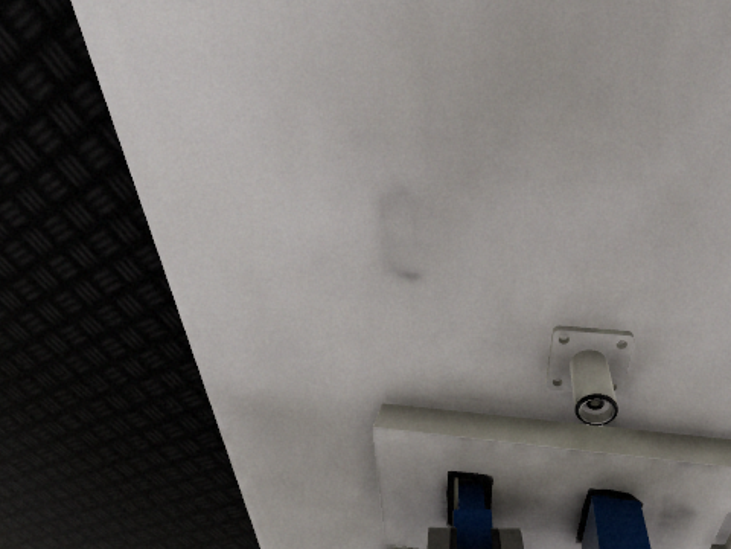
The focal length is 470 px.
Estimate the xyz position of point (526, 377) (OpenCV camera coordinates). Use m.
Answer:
(0.041, 0.025, 0.107)

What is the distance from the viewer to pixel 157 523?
0.659 ft

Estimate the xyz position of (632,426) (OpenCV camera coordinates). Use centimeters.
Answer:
(6.7, 3.8, 10.4)

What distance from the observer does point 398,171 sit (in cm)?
9.4

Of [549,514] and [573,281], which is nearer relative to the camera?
[573,281]

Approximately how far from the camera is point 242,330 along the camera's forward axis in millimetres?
127

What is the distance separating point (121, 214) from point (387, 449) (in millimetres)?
87

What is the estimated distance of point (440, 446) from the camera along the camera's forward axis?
11.4 cm

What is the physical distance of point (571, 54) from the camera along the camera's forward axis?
2.92 inches

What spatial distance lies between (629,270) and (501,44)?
4.9cm

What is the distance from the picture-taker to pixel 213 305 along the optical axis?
0.125m

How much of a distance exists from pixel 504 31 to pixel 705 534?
4.97 inches

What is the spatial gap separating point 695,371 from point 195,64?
0.120m

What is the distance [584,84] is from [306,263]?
67 mm

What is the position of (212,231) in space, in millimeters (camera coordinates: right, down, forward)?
(-31, -9, 114)

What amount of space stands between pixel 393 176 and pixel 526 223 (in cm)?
2.8

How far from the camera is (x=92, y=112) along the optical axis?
117mm

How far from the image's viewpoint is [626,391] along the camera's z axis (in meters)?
0.100

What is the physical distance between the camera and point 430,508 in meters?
0.127
